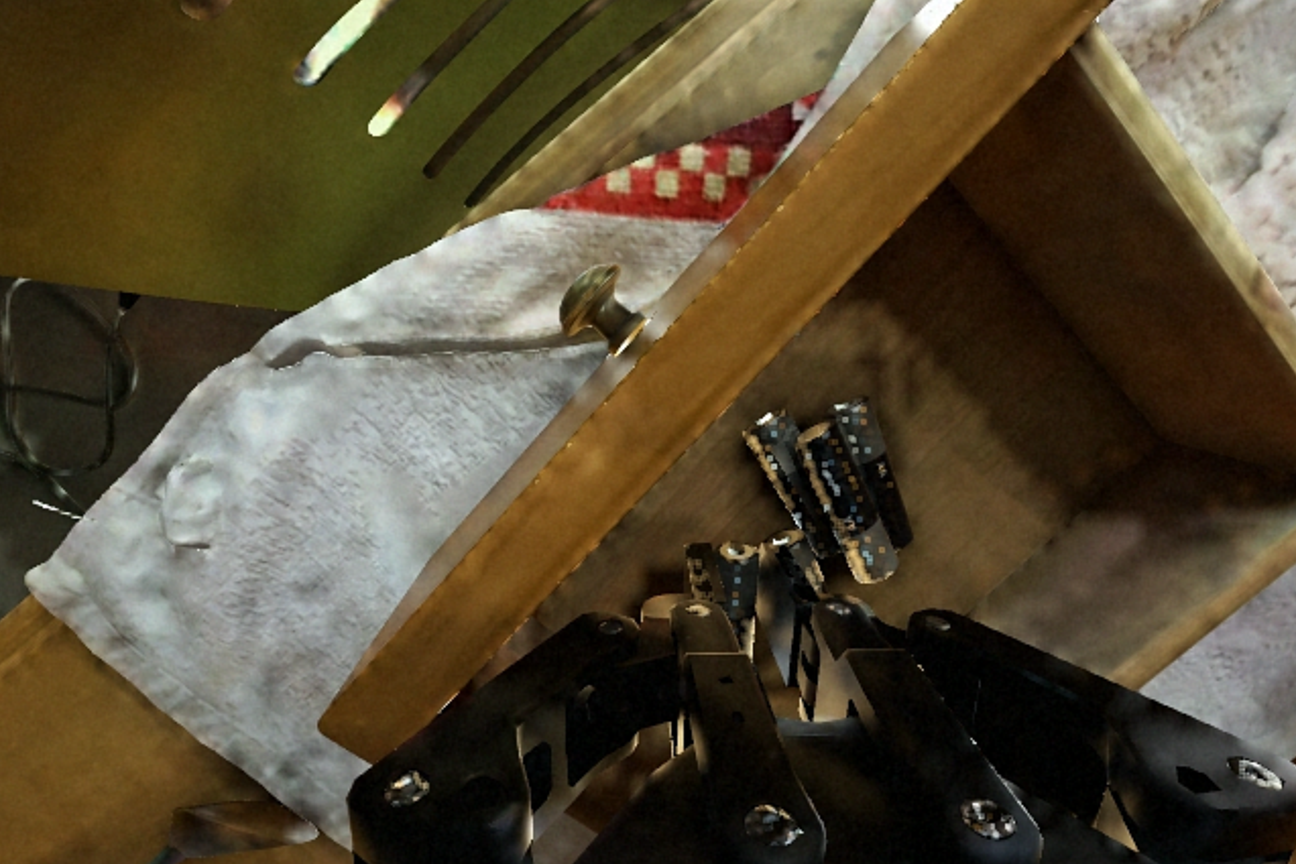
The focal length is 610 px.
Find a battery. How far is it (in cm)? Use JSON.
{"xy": [871, 549], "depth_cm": 17.4}
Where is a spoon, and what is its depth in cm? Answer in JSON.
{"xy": [230, 830], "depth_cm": 23.6}
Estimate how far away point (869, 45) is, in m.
0.159
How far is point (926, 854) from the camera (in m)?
0.072
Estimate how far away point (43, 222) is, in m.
0.195
